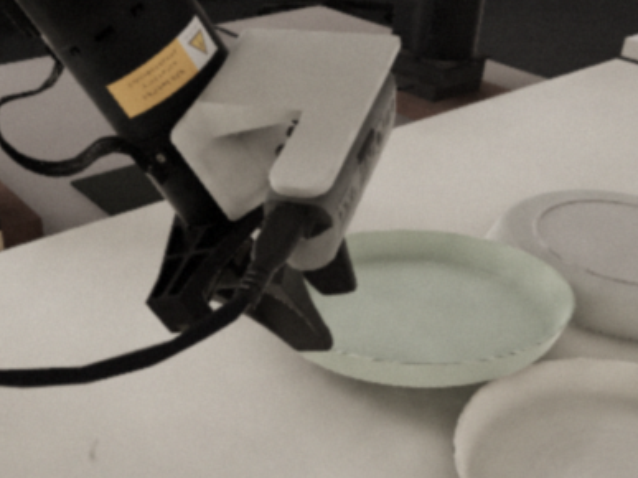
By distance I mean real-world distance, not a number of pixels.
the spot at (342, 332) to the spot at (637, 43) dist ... 80.2 cm
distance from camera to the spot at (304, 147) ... 27.4 cm
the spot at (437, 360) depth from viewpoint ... 46.8 cm
